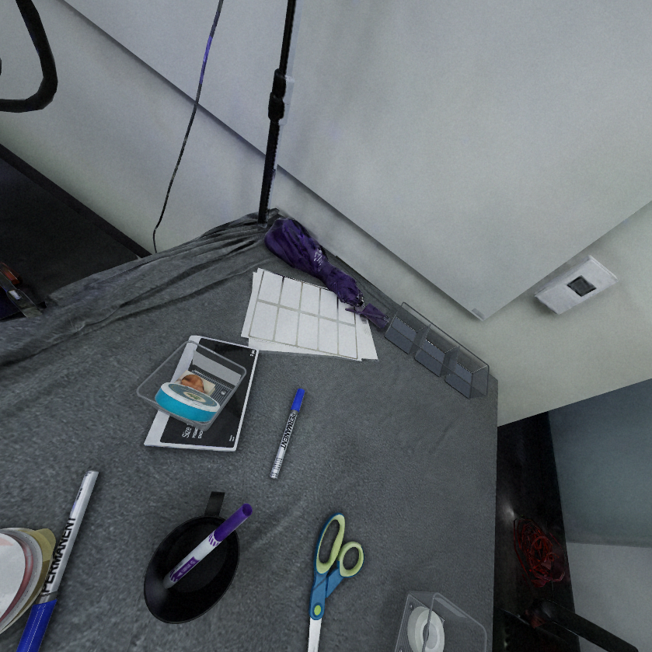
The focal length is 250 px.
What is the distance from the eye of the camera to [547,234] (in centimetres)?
49.1

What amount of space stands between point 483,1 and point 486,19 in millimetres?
20

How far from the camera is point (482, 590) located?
0.38 metres

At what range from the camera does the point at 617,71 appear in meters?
0.36

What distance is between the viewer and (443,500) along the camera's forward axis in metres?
0.46

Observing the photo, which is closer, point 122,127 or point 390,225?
point 390,225

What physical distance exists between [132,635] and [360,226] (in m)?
0.81

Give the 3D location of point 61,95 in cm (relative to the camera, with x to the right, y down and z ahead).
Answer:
(-87.3, -76.5, 105.1)

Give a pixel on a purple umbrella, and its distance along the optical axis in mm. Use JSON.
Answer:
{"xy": [280, 237], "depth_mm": 673}

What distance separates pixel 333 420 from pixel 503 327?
0.55m

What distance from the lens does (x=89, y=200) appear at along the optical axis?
53.55 inches

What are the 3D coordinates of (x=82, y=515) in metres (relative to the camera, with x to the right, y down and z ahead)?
(-0.284, 0.233, 0.314)

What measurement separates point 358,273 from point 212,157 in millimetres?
565

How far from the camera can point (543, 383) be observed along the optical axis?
26.71 inches

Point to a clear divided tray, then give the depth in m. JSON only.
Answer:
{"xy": [445, 362], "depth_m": 0.692}

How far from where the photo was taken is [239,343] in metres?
0.53

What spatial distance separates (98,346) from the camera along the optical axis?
447 millimetres

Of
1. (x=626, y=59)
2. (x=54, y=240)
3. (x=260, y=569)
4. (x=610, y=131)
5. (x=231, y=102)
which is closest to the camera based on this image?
(x=260, y=569)

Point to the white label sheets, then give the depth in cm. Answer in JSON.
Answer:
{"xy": [287, 300], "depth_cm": 63.8}

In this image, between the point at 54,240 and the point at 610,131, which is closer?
the point at 610,131
